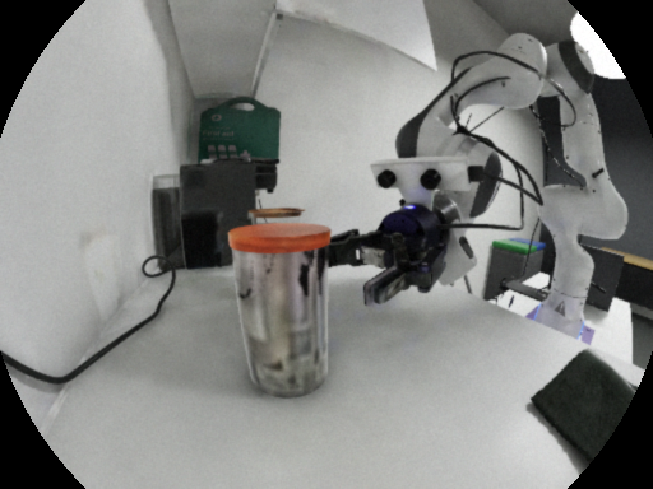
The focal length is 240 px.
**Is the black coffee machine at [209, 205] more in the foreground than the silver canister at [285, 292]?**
no

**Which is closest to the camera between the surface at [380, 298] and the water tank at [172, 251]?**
The surface at [380, 298] sits closer.

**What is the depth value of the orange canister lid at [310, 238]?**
I'd say 14.5 centimetres.

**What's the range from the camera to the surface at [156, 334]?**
22.8 centimetres from the camera.

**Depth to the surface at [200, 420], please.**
12.7 centimetres, roughly.

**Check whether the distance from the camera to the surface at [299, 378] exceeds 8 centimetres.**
yes

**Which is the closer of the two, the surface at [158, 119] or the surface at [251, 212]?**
The nearer one is the surface at [251, 212].

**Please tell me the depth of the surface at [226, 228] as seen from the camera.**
Estimated at 50.1 centimetres.

